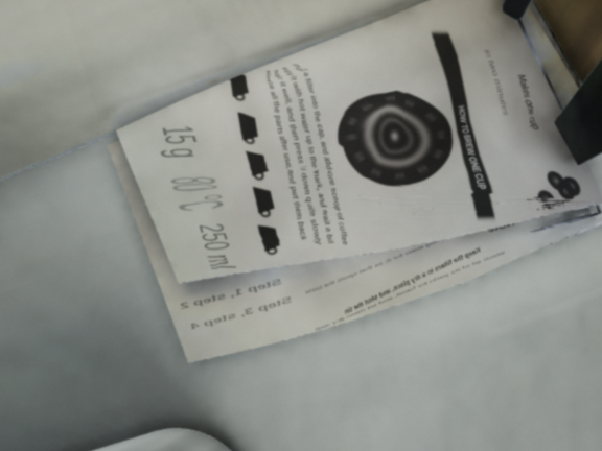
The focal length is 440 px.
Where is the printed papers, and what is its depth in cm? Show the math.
Pixel: (360, 128)
Endpoints: (164, 247), (553, 90)
Span in the image = √((553 − 164)² + (247 − 90)²) = 419 px
Actual span ≈ 18.6 cm
Distance from the camera = focal length × actual span ÷ span in the image = 440 × 18.6 ÷ 419 = 19.5 cm
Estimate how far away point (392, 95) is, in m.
0.20
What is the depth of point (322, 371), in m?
0.19
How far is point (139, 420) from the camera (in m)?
0.20
